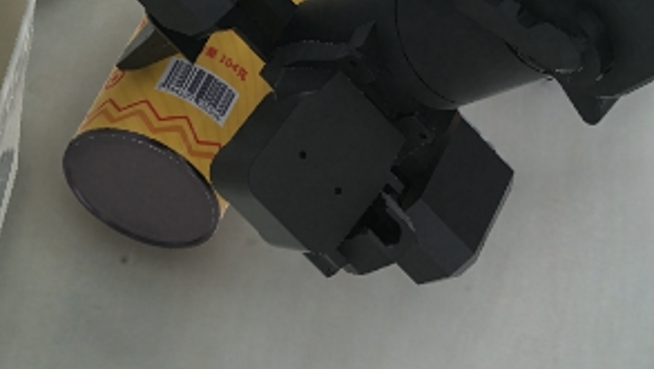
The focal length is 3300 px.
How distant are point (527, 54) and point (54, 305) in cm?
27.7

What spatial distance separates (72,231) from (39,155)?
4.1cm

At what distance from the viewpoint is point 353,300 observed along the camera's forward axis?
133.3cm

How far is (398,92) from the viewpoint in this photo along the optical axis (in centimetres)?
120.4

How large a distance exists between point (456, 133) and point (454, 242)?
44mm

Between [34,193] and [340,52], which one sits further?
[34,193]

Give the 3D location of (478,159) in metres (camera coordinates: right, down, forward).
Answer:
(0.059, -0.010, 1.285)

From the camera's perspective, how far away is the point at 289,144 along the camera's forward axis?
1193 millimetres

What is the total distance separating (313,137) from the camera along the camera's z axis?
1.198 m

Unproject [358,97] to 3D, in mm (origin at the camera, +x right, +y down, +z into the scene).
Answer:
(11, -32, 1206)

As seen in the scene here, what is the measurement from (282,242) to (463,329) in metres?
0.141

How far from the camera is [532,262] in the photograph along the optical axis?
4.432 feet

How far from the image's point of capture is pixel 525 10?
111.4cm

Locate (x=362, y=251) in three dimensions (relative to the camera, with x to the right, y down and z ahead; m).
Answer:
(0.013, 0.024, 1.208)

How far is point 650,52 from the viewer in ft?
3.592

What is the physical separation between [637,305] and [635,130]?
3.48 inches

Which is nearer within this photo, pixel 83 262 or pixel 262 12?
pixel 262 12

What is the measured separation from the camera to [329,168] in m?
1.202

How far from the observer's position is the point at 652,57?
1095mm

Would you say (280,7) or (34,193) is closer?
(280,7)

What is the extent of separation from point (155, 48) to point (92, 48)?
0.131m
